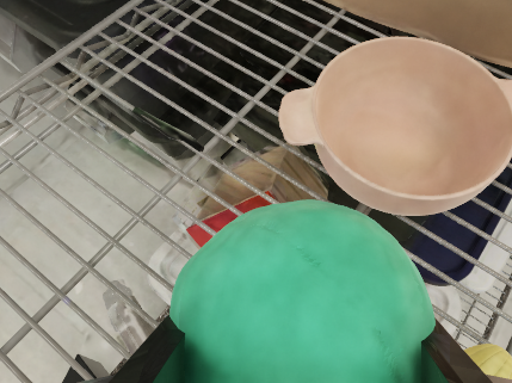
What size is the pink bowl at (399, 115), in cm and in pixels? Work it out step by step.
Real size ≈ 12.1 cm
Edge pixels: (342, 51), (484, 189)
Apparent size = √((484 - 342)² + (189 - 51)²) = 198 px
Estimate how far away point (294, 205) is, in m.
0.103
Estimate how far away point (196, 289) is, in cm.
9.0
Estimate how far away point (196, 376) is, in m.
0.085
